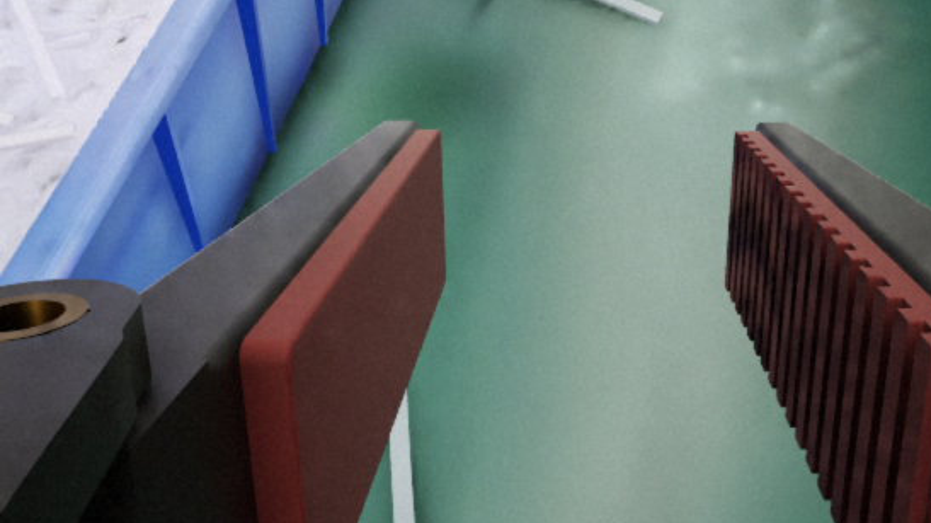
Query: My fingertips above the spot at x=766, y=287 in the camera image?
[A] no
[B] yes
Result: B
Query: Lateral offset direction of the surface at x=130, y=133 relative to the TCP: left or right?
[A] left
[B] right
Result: A
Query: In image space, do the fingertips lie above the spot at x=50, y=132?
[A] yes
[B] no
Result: B
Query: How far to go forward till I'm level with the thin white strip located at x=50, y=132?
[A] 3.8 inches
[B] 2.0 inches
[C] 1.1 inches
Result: A
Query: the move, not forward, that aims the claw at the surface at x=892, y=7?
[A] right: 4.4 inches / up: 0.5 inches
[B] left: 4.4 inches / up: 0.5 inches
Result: A
